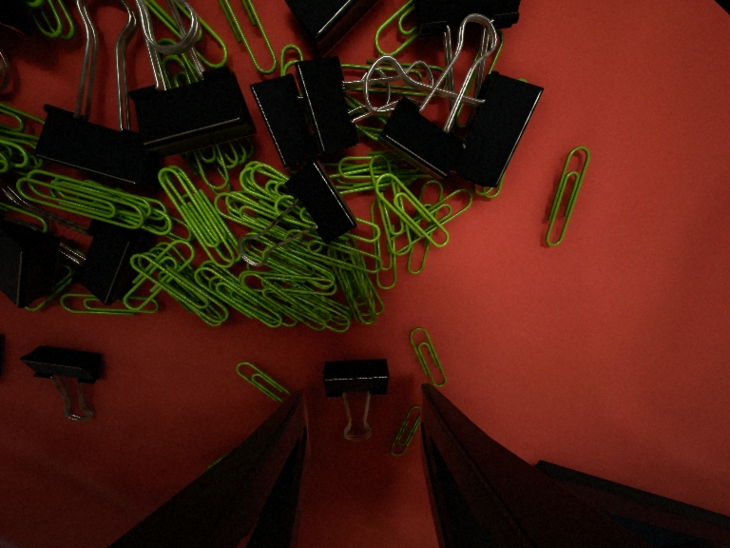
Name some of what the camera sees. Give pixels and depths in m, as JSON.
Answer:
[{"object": "black binder clip", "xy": [336, 374], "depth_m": 0.098}, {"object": "green paper clip", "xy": [251, 314], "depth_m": 0.088}]

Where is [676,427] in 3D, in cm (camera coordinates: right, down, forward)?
(15.6, 7.7, 13.2)

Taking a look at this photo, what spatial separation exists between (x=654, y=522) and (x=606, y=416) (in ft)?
0.17

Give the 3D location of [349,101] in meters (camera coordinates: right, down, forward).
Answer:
(-0.004, -0.047, 0.071)

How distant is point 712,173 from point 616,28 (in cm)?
6.0

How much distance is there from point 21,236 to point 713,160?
21.2cm

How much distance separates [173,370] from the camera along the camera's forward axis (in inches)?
4.05

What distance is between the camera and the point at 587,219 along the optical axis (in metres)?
0.09

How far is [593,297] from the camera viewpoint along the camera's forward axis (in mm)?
102

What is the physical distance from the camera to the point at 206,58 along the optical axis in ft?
0.23

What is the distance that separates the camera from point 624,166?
0.09 m

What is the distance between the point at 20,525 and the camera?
0.12 meters

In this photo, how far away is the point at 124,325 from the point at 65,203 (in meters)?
0.05

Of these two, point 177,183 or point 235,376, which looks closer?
point 177,183

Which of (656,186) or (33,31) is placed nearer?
(33,31)

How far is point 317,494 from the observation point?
0.13 m

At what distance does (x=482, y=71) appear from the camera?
6.8 cm

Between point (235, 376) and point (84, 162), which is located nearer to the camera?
point (84, 162)
